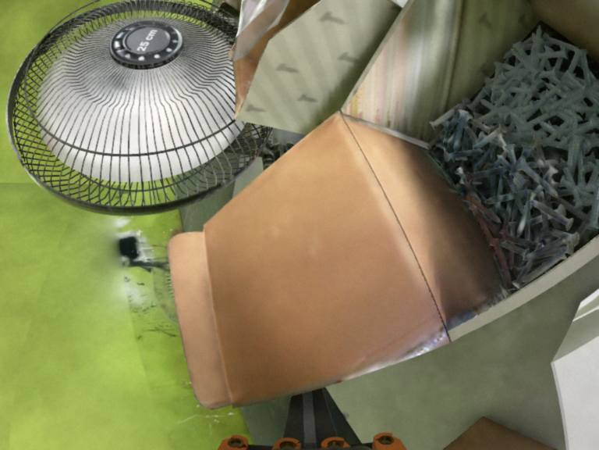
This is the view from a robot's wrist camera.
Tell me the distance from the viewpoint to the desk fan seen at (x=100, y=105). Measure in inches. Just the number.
8.6
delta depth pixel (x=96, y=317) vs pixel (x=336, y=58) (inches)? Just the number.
23.6
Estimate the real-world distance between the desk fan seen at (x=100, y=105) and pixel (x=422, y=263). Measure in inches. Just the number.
11.5
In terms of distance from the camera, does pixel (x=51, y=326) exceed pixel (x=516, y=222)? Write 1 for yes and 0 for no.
1
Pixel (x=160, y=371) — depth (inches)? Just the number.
26.3
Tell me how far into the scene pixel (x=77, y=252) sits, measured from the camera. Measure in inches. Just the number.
37.9
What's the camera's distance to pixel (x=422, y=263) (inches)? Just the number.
4.3
